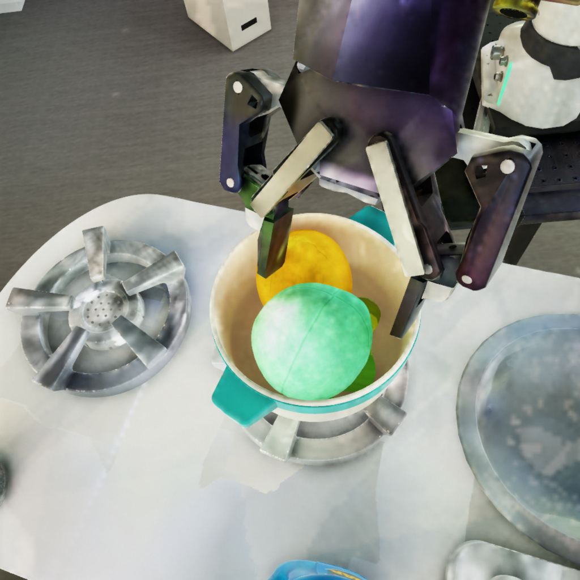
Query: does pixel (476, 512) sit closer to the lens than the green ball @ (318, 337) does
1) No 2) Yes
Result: 1
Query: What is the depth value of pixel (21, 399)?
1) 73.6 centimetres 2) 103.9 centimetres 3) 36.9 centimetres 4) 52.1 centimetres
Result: 3
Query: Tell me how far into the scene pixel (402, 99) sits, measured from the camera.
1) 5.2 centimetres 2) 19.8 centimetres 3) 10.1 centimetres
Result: 2
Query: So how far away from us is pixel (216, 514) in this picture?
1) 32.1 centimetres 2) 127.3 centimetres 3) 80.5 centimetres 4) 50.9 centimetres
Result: 1
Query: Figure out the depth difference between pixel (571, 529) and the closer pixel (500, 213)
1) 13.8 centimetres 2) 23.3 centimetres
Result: 1
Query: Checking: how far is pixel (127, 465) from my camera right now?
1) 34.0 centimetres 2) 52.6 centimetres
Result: 1
